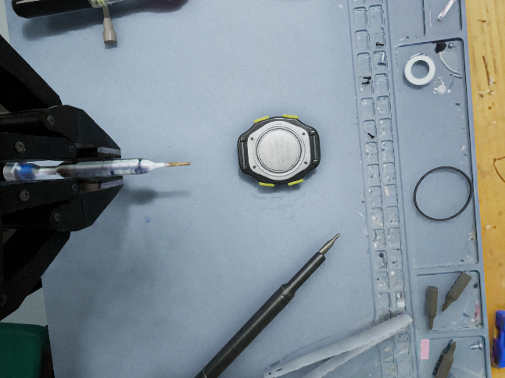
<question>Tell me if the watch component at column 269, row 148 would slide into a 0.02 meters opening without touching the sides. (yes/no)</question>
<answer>No.</answer>
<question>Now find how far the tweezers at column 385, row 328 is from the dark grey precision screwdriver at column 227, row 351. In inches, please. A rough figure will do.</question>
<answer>4 inches.</answer>
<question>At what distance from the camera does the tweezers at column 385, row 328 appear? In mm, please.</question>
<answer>178 millimeters.</answer>
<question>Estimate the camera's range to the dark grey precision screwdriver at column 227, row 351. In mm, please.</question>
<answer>184 millimeters.</answer>
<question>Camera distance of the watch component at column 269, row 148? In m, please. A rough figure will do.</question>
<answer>0.17 meters.</answer>
